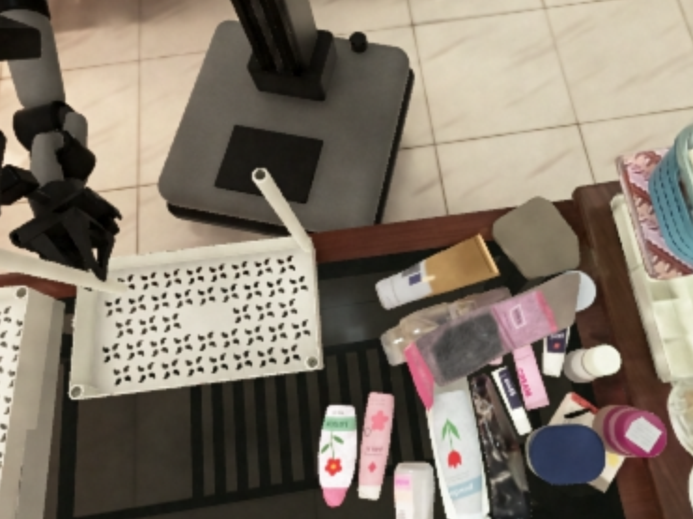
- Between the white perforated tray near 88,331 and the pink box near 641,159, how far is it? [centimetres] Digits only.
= 77.0
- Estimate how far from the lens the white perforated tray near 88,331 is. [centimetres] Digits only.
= 78.0
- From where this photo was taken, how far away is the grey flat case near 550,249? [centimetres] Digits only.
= 73.9
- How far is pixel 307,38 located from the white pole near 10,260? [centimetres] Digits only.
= 73.6
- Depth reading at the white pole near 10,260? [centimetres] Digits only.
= 49.4
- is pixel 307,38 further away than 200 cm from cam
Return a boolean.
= false
